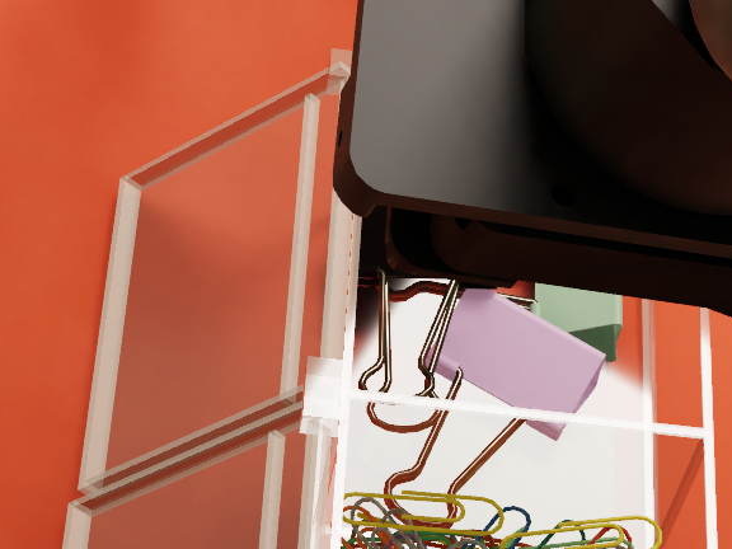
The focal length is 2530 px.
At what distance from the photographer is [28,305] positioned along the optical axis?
514 millimetres

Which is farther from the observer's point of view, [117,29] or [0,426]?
[117,29]

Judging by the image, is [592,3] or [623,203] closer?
[592,3]

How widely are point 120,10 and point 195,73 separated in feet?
0.078

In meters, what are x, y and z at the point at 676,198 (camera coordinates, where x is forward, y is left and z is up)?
(0.354, -0.043, 0.011)

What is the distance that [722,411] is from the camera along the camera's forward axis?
521 mm

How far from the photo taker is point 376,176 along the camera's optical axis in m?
0.349

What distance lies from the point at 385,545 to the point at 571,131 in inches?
5.57

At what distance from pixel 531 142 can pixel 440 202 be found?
16 mm

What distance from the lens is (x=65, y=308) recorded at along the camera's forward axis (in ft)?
1.689

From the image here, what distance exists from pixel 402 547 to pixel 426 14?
142 millimetres

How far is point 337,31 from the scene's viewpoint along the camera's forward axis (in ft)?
1.860

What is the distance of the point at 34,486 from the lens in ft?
1.608

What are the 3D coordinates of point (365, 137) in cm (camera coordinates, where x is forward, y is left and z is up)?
(35.0, 0.0, 1.9)

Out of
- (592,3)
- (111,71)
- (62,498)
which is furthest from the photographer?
(111,71)

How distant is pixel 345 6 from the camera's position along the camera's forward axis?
22.50 inches

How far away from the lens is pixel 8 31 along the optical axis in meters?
0.555

